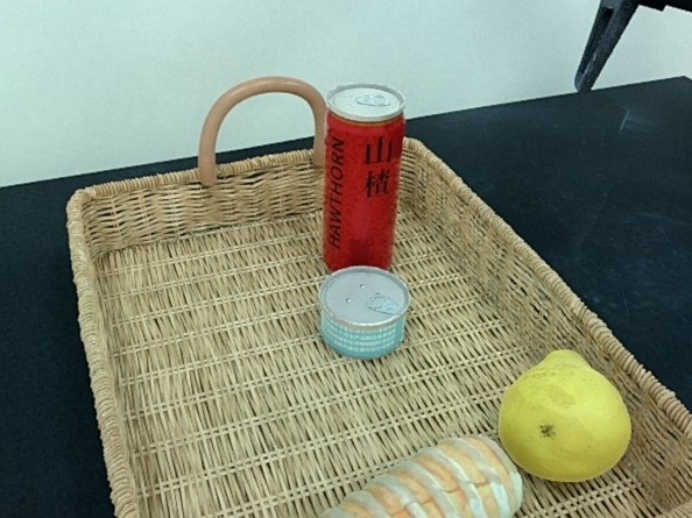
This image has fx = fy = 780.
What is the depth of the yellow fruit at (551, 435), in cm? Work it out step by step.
Actual span: about 6.6 cm
Endpoints: (521, 466), (607, 380)
Apparent span = sqrt((607 - 521)^2 + (466 - 380)^2) = 122 px
Distance = focal length * actual span / apparent span = 780 * 6.6 / 122 = 42.2 cm
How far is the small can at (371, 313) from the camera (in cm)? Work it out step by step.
Actual span: about 5.6 cm
Endpoints: (321, 313), (406, 313)
Apparent span = 406 - 321 = 85 px
Distance = focal length * actual span / apparent span = 780 * 5.6 / 85 = 51.4 cm
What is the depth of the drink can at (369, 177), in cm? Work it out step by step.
Actual span: about 5.3 cm
Endpoints: (323, 176), (399, 179)
Apparent span = sqrt((399 - 323)^2 + (179 - 176)^2) = 76 px
Distance = focal length * actual span / apparent span = 780 * 5.3 / 76 = 54.4 cm
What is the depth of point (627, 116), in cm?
86.5
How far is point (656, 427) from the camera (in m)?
0.434
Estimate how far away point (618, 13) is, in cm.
48.3
